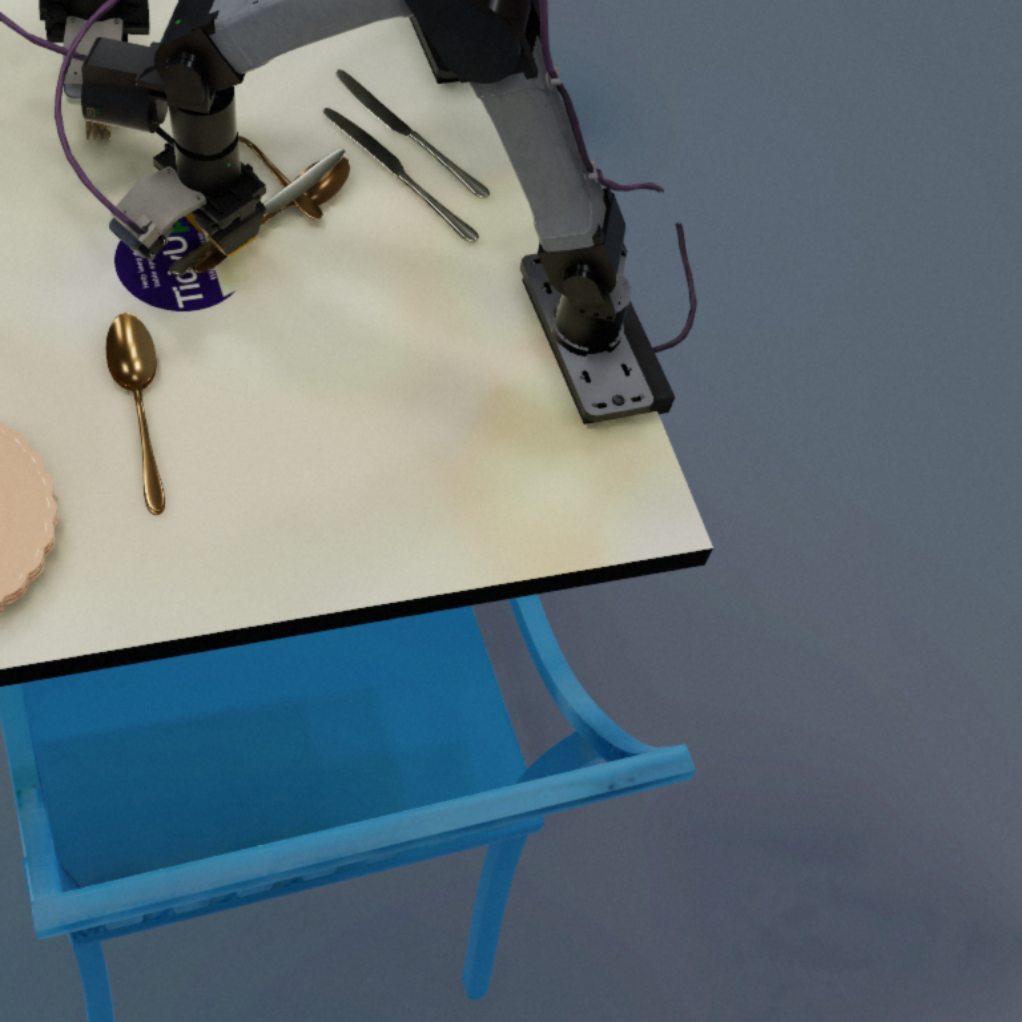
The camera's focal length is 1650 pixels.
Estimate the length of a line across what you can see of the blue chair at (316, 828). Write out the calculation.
Physical size ≈ 52.8 cm
Edge pixels: (25, 879), (693, 764)
Size in pixels = √((693 - 25)² + (879 - 764)²) = 678 px
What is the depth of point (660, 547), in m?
1.489
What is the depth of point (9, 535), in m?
1.364
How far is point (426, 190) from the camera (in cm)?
168.3
